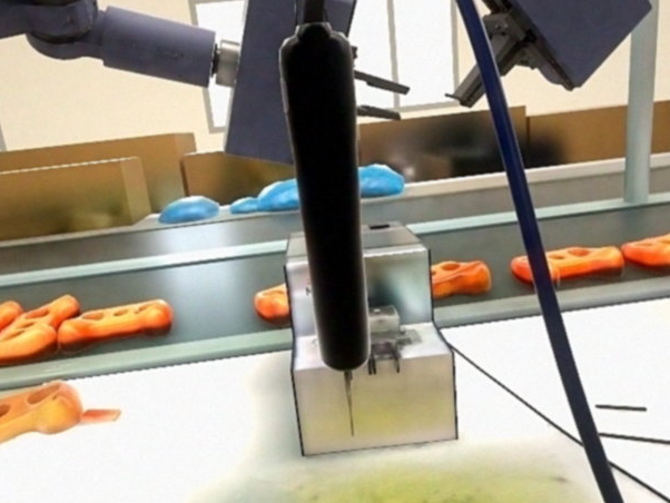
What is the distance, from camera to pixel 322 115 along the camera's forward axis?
21.2 cm

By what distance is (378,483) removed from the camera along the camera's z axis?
1.067 feet

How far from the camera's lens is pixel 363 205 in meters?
1.386

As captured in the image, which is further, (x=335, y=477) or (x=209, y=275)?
(x=209, y=275)

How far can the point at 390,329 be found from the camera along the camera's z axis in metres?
0.360

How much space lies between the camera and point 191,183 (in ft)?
6.290

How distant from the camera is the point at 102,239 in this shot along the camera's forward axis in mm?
1272

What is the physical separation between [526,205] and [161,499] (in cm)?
32.4

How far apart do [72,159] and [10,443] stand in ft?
5.758

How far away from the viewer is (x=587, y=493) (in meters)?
0.304

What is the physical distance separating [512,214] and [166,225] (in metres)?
1.023

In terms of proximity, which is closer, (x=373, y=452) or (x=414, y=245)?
(x=373, y=452)

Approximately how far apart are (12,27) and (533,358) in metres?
0.525

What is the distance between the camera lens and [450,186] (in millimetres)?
1558

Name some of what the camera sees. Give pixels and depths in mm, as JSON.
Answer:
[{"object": "cardboard box", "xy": [19, 217], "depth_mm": 1388}]

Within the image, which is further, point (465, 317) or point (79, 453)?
point (465, 317)

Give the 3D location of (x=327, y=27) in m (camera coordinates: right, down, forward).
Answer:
(-0.004, -0.109, 0.204)

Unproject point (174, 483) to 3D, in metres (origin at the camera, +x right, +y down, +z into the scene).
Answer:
(-0.124, 0.177, 0.340)
